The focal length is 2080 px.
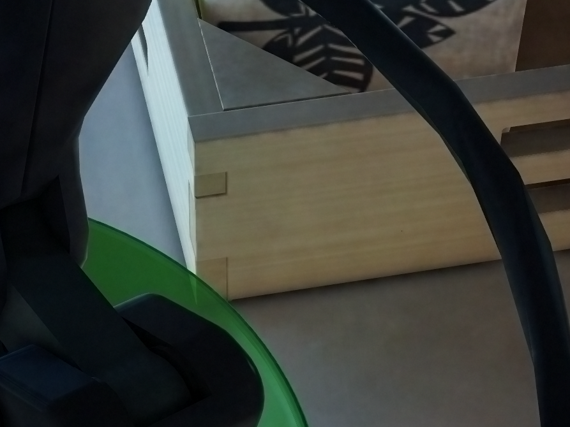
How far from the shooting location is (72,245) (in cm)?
25.0

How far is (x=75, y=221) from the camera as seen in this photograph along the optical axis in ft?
0.819

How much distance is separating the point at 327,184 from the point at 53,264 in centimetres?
22.5

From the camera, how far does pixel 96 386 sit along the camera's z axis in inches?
9.22

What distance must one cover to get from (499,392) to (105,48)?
0.822 ft

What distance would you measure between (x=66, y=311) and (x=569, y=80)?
0.243 m

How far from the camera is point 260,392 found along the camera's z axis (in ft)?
0.797

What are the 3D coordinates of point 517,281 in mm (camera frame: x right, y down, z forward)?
(21, 6, 186)

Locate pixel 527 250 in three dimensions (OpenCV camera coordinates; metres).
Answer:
(0.022, 0.003, 0.186)

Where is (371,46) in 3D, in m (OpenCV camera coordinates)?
(0.008, -0.016, 0.193)

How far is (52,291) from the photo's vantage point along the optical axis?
0.245 metres

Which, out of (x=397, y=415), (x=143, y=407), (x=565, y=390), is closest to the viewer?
(x=565, y=390)

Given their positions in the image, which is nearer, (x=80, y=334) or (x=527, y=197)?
(x=527, y=197)

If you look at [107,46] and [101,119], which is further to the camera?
[101,119]

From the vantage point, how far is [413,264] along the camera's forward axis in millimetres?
496

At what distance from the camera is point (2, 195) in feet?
0.793

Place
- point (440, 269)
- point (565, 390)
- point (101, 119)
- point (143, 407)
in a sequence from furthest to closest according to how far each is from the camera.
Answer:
point (101, 119)
point (440, 269)
point (143, 407)
point (565, 390)

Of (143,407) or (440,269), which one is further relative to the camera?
(440,269)

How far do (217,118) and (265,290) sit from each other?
54mm

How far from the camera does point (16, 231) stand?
0.817ft

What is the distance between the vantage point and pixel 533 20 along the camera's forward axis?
555 mm

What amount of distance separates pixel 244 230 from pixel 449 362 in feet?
0.185

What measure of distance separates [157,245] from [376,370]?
64 mm
